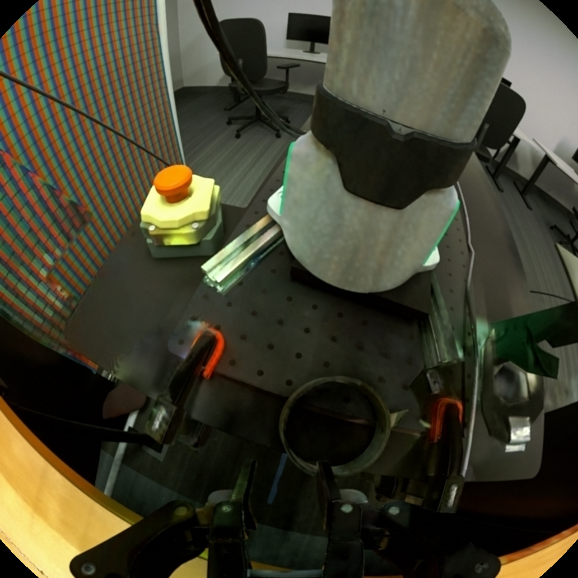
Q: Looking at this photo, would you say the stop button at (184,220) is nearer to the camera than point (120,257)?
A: Yep.
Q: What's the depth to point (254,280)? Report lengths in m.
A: Looks like 0.259 meters.
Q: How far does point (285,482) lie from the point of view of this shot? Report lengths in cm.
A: 81.2 centimeters from the camera.
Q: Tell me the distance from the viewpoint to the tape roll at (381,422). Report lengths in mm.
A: The tape roll at (381,422) sits about 180 millimeters away.
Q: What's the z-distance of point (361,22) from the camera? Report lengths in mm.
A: Around 77 millimeters.
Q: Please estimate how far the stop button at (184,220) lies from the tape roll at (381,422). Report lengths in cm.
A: My estimate is 25.4 centimeters.
